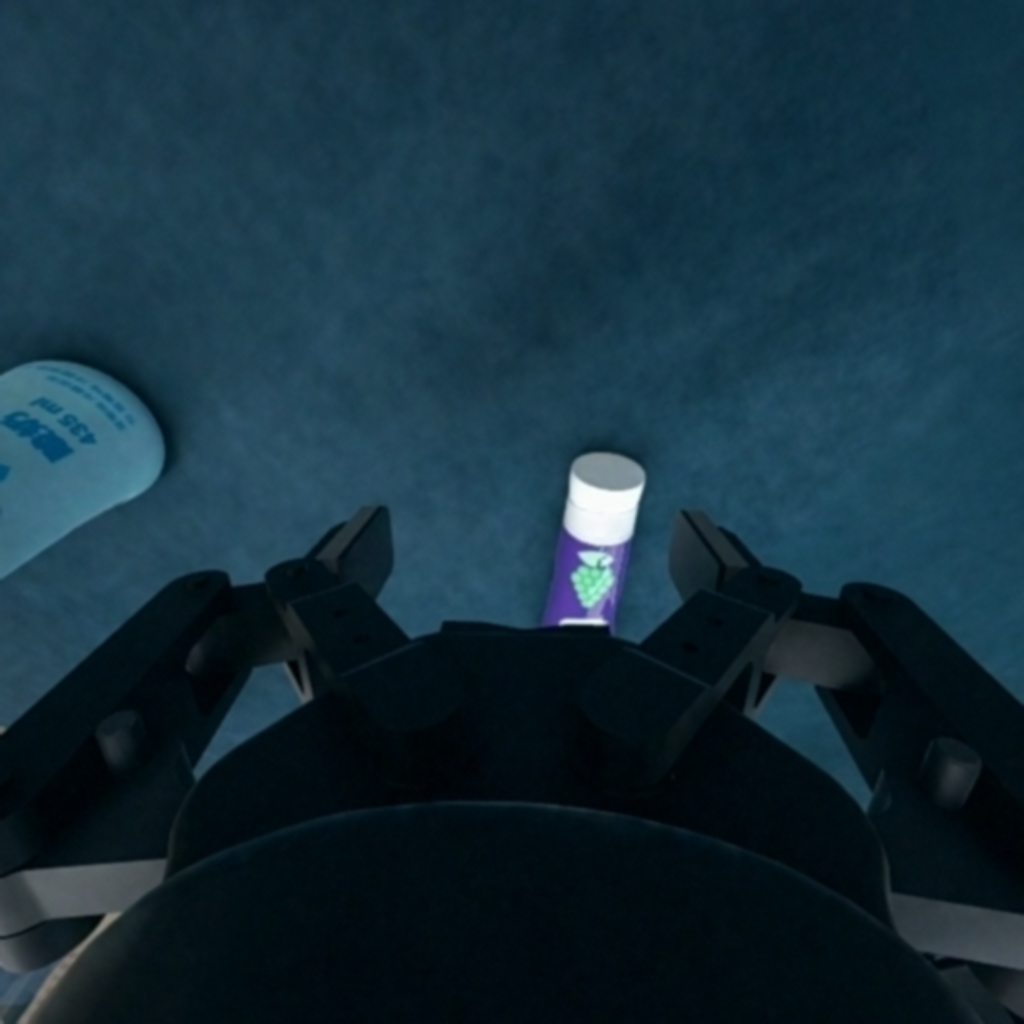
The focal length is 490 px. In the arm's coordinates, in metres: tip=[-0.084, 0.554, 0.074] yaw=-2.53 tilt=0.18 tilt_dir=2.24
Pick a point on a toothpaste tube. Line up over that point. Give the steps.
Toothpaste tube: at (583, 560)
Spot straight below the gripper: (530, 422)
Offset right in the image ≈ 0.025 m
Offset up in the image ≈ -0.057 m
Image right, in the arm's axes = (cos(yaw), sin(yaw)) = (cos(-2.53), sin(-2.53)) = (-0.819, -0.574)
Image up, in the arm's axes = (-sin(yaw), cos(yaw)) = (0.574, -0.819)
Move = offset right · image right + offset up · image up = 0.025 · (-0.819, -0.574) + (-0.057) · (0.574, -0.819) = (-0.053, 0.032) m
Target = tip + move = (-0.084, 0.554) + (-0.053, 0.032) = (-0.137, 0.586) m
Distance to move = √((-0.053)² + 0.032²) = 0.062 m
Lined up before the move (within 0.02 m)? 0.062 ≥ 0.02, so no
